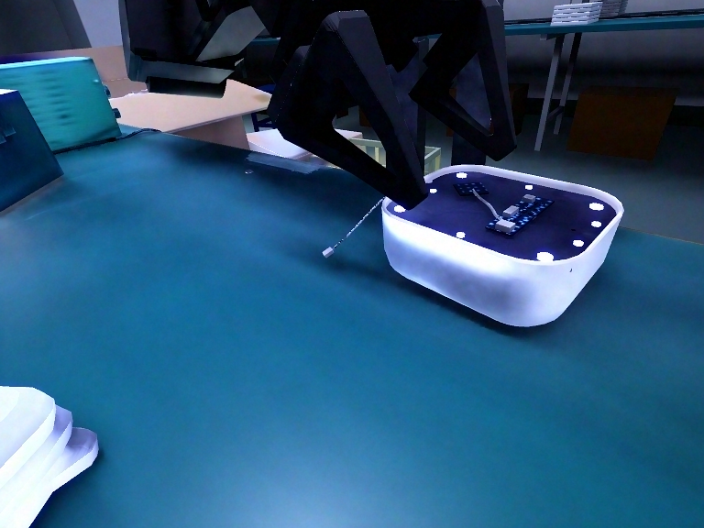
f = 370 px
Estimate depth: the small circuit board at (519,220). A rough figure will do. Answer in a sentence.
The small circuit board at (519,220) is at a depth of 0.17 meters.
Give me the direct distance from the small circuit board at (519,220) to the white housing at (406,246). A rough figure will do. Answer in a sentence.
The distance from the small circuit board at (519,220) to the white housing at (406,246) is 0.05 meters.
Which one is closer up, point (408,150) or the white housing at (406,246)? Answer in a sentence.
Comparing how far point (408,150) and the white housing at (406,246) are from the camera, the nearer is point (408,150).
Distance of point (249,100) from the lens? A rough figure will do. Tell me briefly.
The depth of point (249,100) is 1.12 meters.
